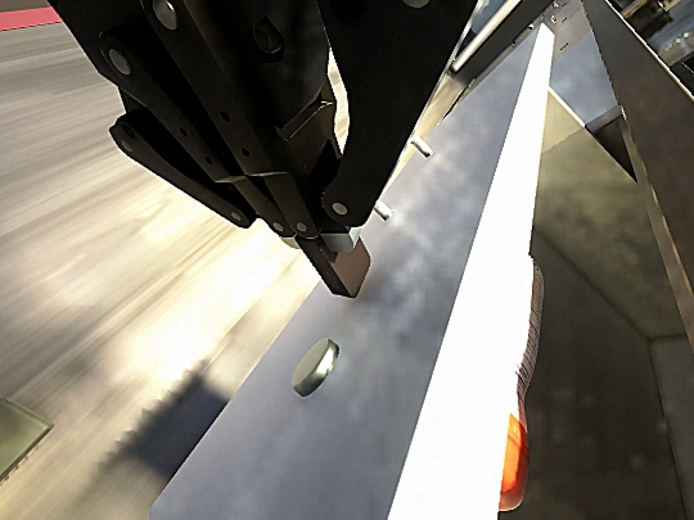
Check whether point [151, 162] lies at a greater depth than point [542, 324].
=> no
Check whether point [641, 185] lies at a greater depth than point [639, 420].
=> no
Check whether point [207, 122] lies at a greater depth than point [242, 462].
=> no
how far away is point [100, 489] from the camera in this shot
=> approximately 0.56 m
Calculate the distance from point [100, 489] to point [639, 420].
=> approximately 0.90 m
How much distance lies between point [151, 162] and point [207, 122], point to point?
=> approximately 0.04 m
